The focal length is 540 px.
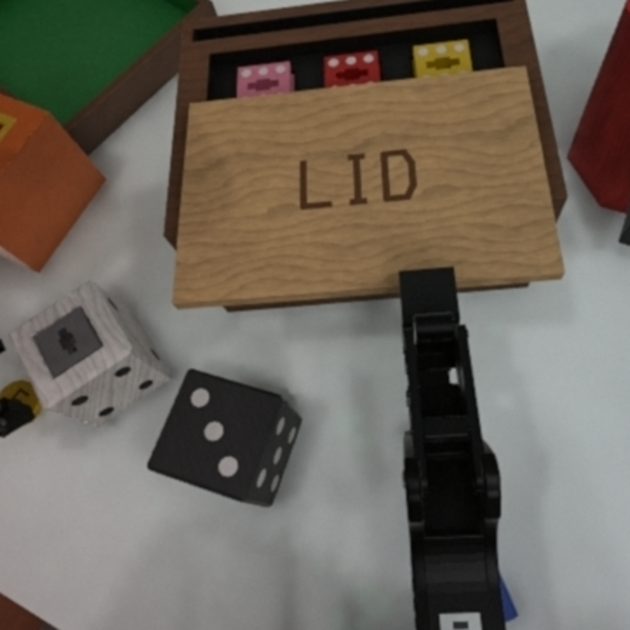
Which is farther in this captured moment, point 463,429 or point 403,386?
point 403,386

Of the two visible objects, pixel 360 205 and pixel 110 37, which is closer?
pixel 360 205

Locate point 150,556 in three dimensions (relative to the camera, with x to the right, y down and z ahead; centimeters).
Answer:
(-8.1, 12.0, 27.0)

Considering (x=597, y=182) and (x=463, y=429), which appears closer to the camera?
(x=463, y=429)

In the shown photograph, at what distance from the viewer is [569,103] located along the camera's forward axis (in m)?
0.329

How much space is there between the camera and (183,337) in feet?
1.029

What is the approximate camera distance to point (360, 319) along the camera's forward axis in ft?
0.980

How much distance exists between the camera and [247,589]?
0.256 metres

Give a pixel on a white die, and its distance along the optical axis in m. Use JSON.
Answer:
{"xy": [120, 379], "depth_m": 0.274}

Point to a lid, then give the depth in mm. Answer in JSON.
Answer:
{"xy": [353, 223], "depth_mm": 217}

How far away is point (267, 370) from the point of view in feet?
0.974

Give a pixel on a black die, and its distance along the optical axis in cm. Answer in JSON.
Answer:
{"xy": [246, 463], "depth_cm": 23.0}

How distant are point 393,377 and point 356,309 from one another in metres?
0.045

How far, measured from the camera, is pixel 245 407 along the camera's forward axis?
239mm

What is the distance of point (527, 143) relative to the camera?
21.7cm

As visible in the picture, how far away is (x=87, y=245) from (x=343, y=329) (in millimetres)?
172

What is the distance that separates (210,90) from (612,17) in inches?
10.64

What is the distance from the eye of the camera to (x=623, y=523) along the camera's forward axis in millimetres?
236

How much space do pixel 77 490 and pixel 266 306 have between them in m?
0.138

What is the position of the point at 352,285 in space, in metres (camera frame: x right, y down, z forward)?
(0.014, -0.011, 0.207)
